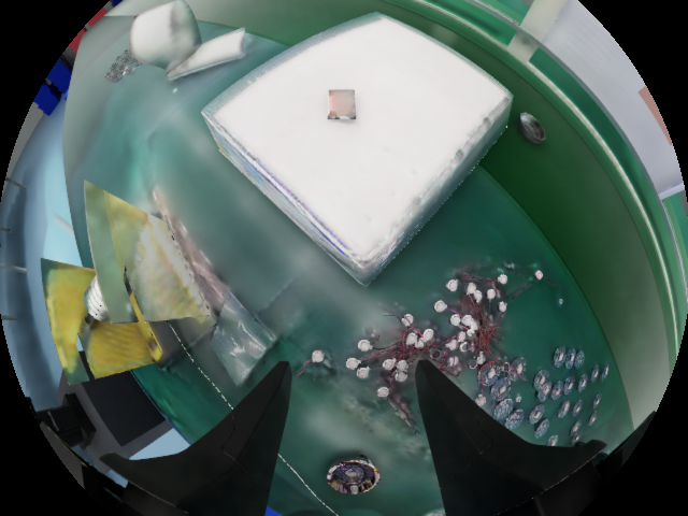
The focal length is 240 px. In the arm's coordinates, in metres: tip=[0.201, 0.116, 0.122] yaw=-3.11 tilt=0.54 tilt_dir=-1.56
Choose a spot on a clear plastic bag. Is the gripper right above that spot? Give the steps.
Clear plastic bag: pixel (243, 332)
Going straight down, the gripper lands at: (349, 344)
Gap right in the image ≈ -0.072 m
Gap up in the image ≈ 0.006 m
Image right, in the arm's axes = (cos(yaw), sin(yaw)) = (cos(-3.11), sin(-3.11)) = (-1.000, -0.032)
Image up, in the arm's axes = (-sin(yaw), cos(yaw)) = (0.032, -1.000)
Move = gap right × image right + gap up × image up = -0.072 × (-1.000, -0.032) + 0.006 × (0.032, -1.000) = (0.072, -0.004) m
Target = tip + move = (0.201, 0.116) + (0.072, -0.004) = (0.273, 0.112) m
Length of the move = √(0.072² + (-0.004)²) = 0.072 m
Lined up (within 0.02 m)? 0.072 ≥ 0.02, so no
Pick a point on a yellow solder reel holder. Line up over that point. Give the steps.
Yellow solder reel holder: pixel (112, 342)
Going straight down, the gripper lands at: (349, 344)
Gap right in the image ≈ -0.170 m
Gap up in the image ≈ -0.011 m
Image right, in the arm's axes = (cos(yaw), sin(yaw)) = (cos(-3.11), sin(-3.11)) = (-1.000, -0.032)
Image up, in the arm's axes = (-sin(yaw), cos(yaw)) = (0.032, -1.000)
Move = gap right × image right + gap up × image up = -0.170 × (-1.000, -0.032) + (-0.011) × (0.032, -1.000) = (0.170, 0.016) m
Target = tip + move = (0.201, 0.116) + (0.170, 0.016) = (0.371, 0.132) m
Length of the move = √(0.170² + 0.016²) = 0.171 m
Lined up before moving (within 0.02 m)? 0.171 ≥ 0.02, so no
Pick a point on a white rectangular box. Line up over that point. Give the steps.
White rectangular box: pixel (297, 153)
Going straight down, the gripper lands at: (349, 344)
Gap right in the image ≈ -0.031 m
Gap up in the image ≈ 0.114 m
Image right, in the arm's axes = (cos(yaw), sin(yaw)) = (cos(-3.11), sin(-3.11)) = (-1.000, -0.032)
Image up, in the arm's axes = (-sin(yaw), cos(yaw)) = (0.032, -1.000)
Move = gap right × image right + gap up × image up = -0.031 × (-1.000, -0.032) + 0.114 × (0.032, -1.000) = (0.035, -0.113) m
Target = tip + move = (0.201, 0.116) + (0.035, -0.113) = (0.236, 0.003) m
Length of the move = √(0.035² + (-0.113)²) = 0.118 m
Lined up before moving (within 0.02 m)? 0.118 ≥ 0.02, so no
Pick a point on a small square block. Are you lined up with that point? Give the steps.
Small square block: pixel (337, 101)
Going straight down, the gripper lands at: (349, 344)
Gap right in the image ≈ -0.008 m
Gap up in the image ≈ 0.154 m
Image right, in the arm's axes = (cos(yaw), sin(yaw)) = (cos(-3.11), sin(-3.11)) = (-1.000, -0.032)
Image up, in the arm's axes = (-sin(yaw), cos(yaw)) = (0.032, -1.000)
Move = gap right × image right + gap up × image up = -0.008 × (-1.000, -0.032) + 0.154 × (0.032, -1.000) = (0.013, -0.154) m
Target = tip + move = (0.201, 0.116) + (0.013, -0.154) = (0.214, -0.038) m
Length of the move = √(0.013² + (-0.154)²) = 0.155 m
Lined up (within 0.02 m)? 0.155 ≥ 0.02, so no
